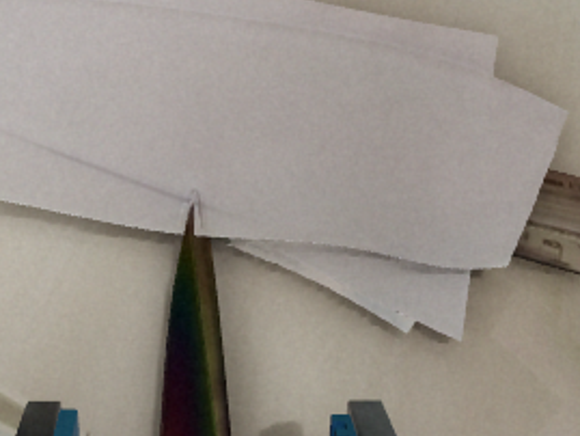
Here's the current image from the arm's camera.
**What's the distance to the spot at pixel (518, 171) from the camera position?**
Roughly 224 millimetres from the viewpoint.

**How far away from the viewer does the spot at pixel (242, 398) sit?**
Its depth is about 190 millimetres.

**Depth of the spot at pixel (509, 206) from the viewer?**
Maybe 216 millimetres.

**How far from the spot at pixel (518, 171) is the spot at pixel (141, 283)?**
My estimate is 103 millimetres.

**For this image, determine the depth of the spot at pixel (141, 283).**
Estimated at 204 millimetres.

**Looking at this photo, what's the depth of the spot at pixel (451, 206)?**
Estimated at 215 millimetres.

